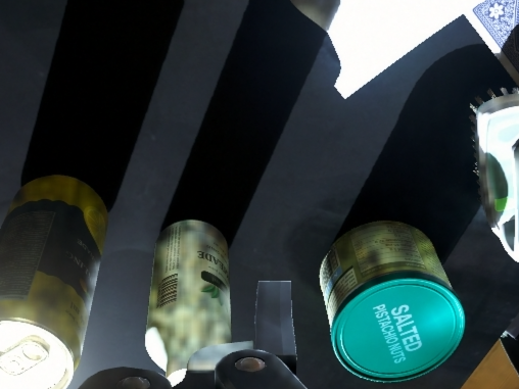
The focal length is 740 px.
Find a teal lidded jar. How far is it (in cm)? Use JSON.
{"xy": [362, 251], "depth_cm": 47.8}
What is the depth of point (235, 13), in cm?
41.3
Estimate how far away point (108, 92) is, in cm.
42.7
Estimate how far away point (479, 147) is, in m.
0.45
